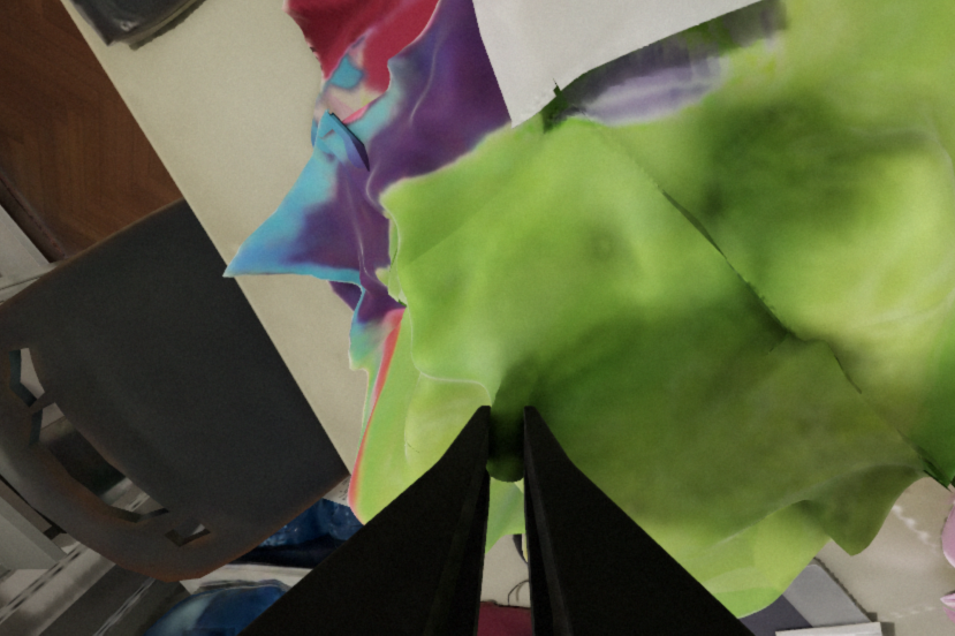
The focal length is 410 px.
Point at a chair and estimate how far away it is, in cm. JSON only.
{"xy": [191, 356], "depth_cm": 49.9}
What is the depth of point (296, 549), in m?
1.360
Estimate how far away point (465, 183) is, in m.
0.177
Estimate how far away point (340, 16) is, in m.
0.314
